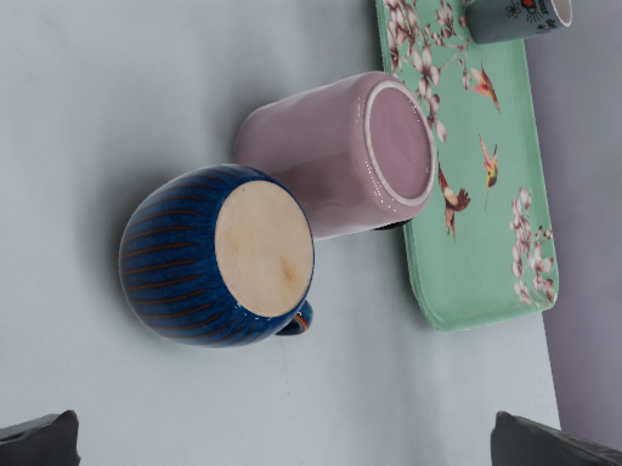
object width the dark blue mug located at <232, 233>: 9.1 centimetres.
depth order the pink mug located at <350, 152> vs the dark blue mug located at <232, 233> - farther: The pink mug.
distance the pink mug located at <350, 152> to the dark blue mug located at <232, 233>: 8.2 centimetres.
